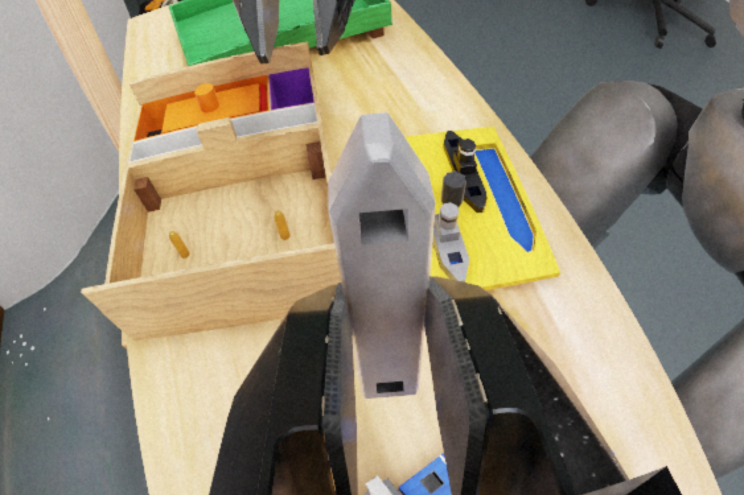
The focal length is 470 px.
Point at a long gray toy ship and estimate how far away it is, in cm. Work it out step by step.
Pixel: (386, 283)
Edge pixels: (337, 258), (431, 251)
Size in the image = sqrt((431 - 337)**2 + (258 - 251)**2) = 94 px
Physical size ~ 1.6 cm
Depth = focal length * physical size / size in the image = 470 * 1.6 / 94 = 8.0 cm
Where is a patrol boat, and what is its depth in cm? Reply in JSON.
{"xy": [447, 222], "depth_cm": 25.5}
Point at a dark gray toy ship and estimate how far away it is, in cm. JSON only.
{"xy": [476, 196], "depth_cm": 28.2}
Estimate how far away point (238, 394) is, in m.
0.070
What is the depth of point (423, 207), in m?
0.071
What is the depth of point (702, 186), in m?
0.273
